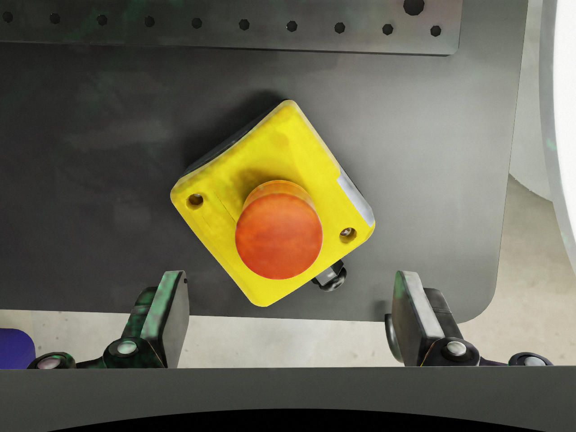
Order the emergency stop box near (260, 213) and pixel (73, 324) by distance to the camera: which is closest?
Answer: It's the emergency stop box near (260, 213).
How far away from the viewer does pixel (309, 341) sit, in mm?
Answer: It's roughly 1190 millimetres from the lens.
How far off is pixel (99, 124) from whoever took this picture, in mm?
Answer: Around 320 millimetres.
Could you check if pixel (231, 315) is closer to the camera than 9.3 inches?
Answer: no
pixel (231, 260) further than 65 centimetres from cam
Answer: no
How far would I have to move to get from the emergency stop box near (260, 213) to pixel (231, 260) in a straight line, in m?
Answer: Around 0.06 metres, point to point.
